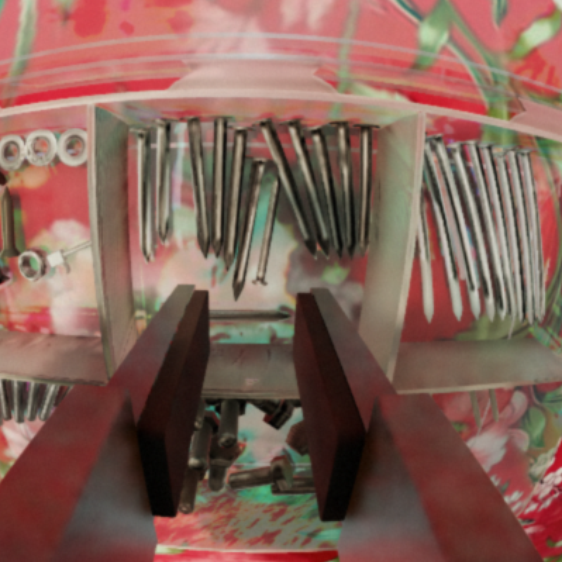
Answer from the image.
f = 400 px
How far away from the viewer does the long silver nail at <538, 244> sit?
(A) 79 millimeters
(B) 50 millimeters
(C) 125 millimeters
(C)
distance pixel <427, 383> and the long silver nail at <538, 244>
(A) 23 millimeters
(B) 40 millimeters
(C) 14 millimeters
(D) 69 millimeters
(D)
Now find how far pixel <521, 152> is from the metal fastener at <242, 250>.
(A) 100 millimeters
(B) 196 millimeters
(A)
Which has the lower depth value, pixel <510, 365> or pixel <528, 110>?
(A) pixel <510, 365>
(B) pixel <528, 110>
(B)
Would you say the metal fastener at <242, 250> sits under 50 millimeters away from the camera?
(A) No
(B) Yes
(A)
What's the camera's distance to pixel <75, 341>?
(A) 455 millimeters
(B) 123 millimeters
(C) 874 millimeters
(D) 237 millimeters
(B)
